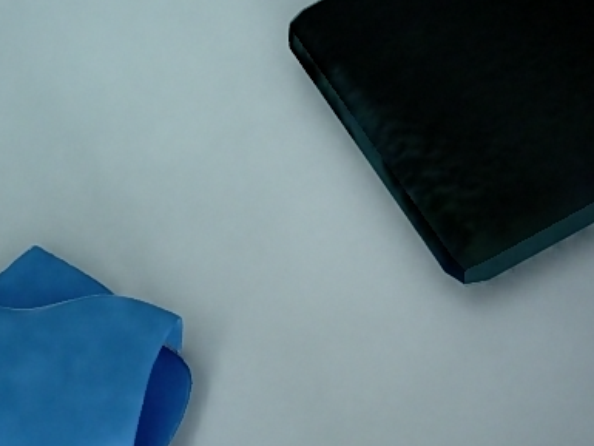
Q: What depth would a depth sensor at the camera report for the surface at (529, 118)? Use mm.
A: 261 mm
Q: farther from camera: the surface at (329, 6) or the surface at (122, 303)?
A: the surface at (329, 6)
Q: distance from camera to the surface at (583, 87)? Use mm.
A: 262 mm
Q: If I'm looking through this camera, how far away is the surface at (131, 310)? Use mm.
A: 247 mm
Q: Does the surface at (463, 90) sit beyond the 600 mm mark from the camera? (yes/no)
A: no
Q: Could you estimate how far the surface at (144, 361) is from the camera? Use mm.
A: 236 mm
